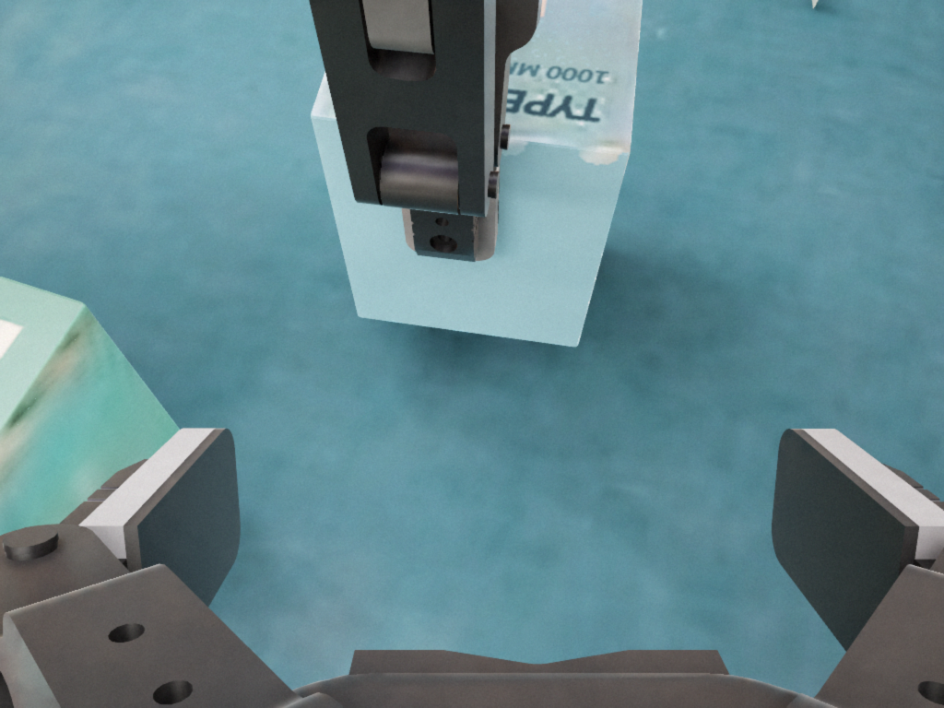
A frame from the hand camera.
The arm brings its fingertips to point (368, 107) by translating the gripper 22 millimetres left, 58 millimetres up and 6 millimetres forward.
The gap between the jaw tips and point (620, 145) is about 79 millimetres.
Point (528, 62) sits 100 millimetres from the gripper's fingertips.
